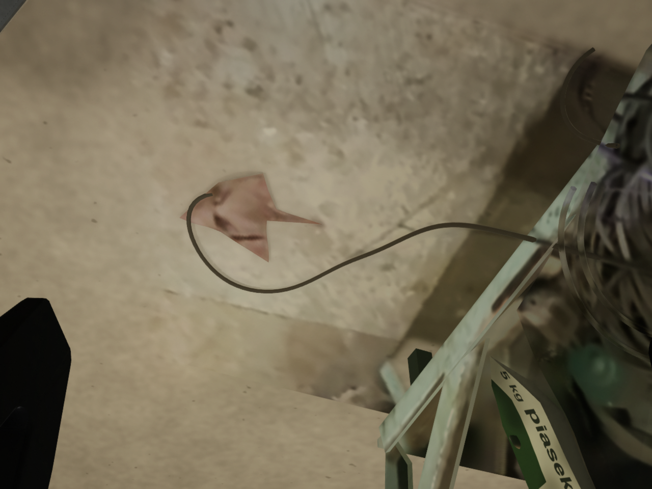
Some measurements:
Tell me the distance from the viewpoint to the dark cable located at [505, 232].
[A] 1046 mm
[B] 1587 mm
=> [A]
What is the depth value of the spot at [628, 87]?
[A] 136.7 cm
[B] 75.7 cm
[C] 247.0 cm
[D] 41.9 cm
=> [B]
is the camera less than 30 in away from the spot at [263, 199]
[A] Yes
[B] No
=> [B]
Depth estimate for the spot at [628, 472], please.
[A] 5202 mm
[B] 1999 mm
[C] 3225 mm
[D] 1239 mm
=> [D]
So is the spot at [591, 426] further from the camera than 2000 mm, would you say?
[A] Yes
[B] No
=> [B]
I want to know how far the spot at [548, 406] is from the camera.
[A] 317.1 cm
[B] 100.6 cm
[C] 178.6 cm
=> [B]
